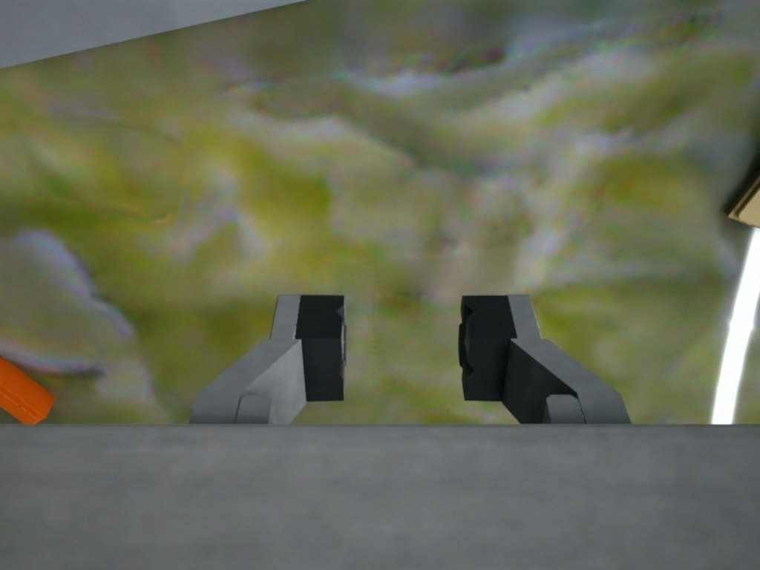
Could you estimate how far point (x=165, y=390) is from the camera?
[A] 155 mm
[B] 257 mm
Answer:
[B]
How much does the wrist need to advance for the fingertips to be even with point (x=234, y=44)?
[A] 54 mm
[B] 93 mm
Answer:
[A]
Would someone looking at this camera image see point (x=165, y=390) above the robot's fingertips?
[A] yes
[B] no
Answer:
[B]
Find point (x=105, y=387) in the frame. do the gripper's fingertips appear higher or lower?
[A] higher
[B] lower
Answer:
[A]
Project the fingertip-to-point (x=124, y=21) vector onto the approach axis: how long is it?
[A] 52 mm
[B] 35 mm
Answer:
[A]
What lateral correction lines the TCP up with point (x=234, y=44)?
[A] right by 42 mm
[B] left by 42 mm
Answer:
[B]
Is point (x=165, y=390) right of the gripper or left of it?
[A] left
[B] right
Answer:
[A]
